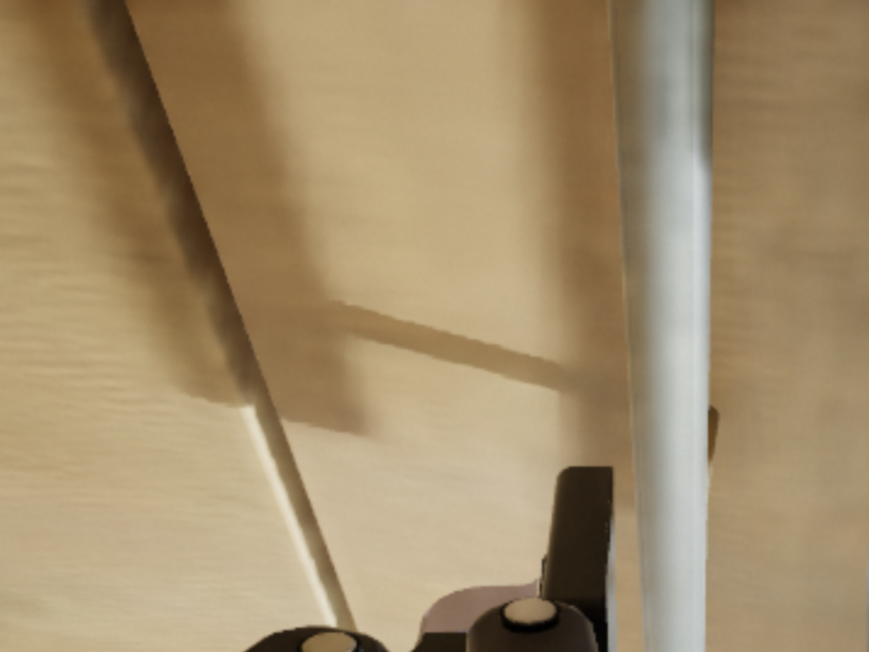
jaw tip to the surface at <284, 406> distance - 5 inches
